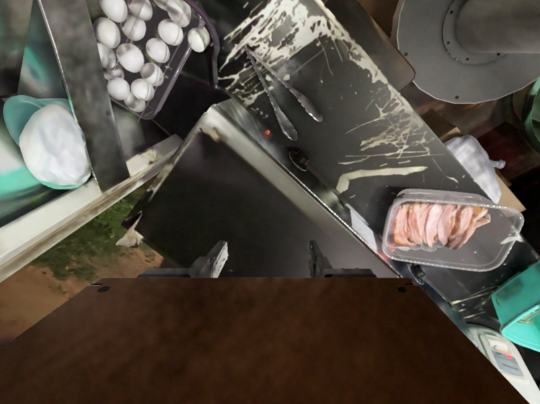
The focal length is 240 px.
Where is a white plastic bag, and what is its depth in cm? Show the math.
Location: (55, 146)
Endpoints: (36, 111), (74, 188)
Apparent size = √((74 − 36)² + (188 − 111)²) = 86 px
Actual size ≈ 11.7 cm
Depth = focal length × actual size / apparent size = 240 × 11.7 / 86 = 32.7 cm
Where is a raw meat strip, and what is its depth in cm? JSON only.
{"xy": [462, 218], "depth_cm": 51.1}
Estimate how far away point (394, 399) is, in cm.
6.3
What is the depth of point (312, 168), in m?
0.587
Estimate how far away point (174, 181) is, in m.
0.530
